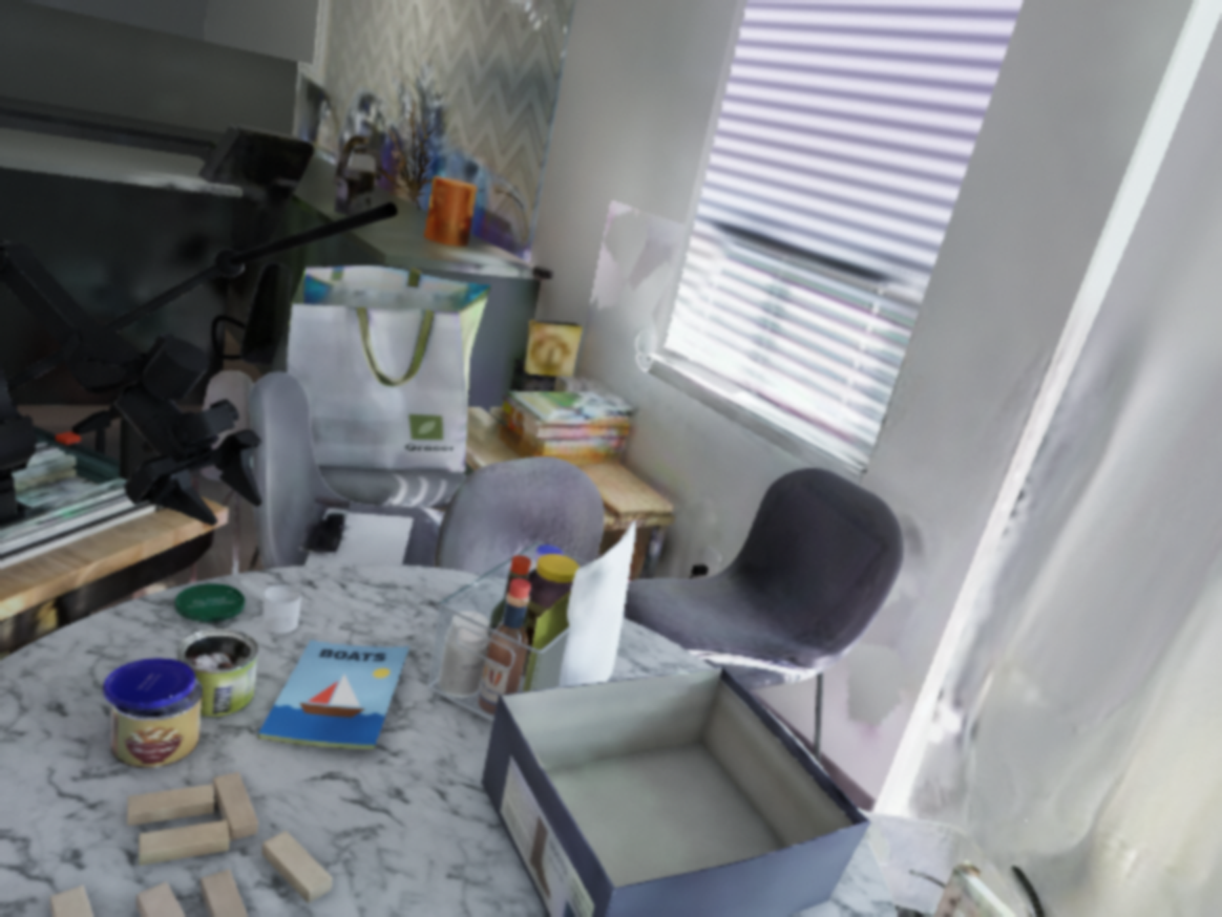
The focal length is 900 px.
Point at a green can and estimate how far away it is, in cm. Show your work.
Position in the image: (209, 654)
Opposite edges: (217, 629), (217, 717)
Size in the image = 717 - 629 = 88 px
Physical size ≈ 10.4 cm
Depth = focal length * physical size / size in the image = 900 * 10.4 / 88 = 106.4 cm
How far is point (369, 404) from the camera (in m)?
2.33
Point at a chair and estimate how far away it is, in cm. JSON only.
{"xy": [781, 583], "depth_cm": 216.8}
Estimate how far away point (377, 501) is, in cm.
229.5
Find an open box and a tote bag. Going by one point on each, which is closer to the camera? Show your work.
Open box: at (726, 799), depth ≈ 106.2 cm
Tote bag: at (390, 367), depth ≈ 231.6 cm
Comparison: 106.2 < 231.6
Closer to the camera: open box
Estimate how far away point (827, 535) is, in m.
2.11
